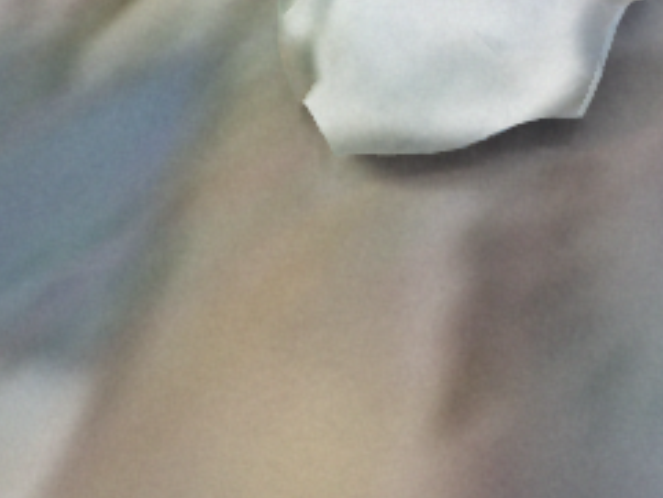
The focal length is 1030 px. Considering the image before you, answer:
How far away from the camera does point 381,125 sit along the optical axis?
0.207 metres

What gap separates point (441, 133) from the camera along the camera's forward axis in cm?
20.5

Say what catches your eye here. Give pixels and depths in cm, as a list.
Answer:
- crumpled white paper [414, 23]: 21.0 cm

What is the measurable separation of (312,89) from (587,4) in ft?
0.199

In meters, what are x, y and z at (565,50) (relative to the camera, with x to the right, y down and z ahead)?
(0.047, -0.040, 0.206)

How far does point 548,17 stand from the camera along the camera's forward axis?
0.211m

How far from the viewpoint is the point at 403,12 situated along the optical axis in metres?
0.210

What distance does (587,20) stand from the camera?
0.679 feet

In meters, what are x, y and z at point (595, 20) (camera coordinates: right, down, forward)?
(0.053, -0.046, 0.206)

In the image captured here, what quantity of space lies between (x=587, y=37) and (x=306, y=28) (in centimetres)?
6.2

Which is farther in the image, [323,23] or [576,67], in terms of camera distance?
[323,23]

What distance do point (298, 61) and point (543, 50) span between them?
0.056 meters

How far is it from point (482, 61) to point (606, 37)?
2.5cm

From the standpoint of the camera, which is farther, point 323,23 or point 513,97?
point 323,23

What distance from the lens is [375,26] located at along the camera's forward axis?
213mm

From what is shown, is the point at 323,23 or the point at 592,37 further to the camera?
the point at 323,23

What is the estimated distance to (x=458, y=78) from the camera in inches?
8.15

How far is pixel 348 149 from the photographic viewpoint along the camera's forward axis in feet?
0.672
